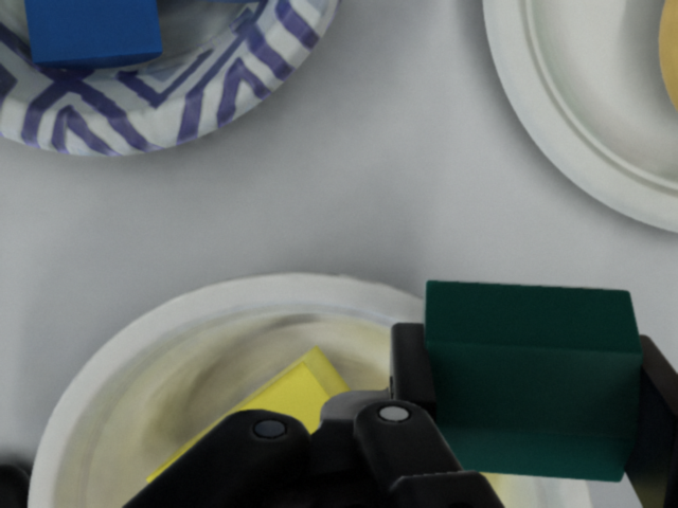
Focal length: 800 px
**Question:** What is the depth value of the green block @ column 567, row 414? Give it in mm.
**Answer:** Around 147 millimeters

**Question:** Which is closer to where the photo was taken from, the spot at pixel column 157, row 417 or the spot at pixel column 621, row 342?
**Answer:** The spot at pixel column 621, row 342

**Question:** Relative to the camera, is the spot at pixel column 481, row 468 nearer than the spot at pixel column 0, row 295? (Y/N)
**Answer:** Y

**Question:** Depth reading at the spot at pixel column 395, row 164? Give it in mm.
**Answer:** Around 255 millimeters

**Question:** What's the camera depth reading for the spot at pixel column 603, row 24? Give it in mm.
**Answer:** Around 240 millimeters

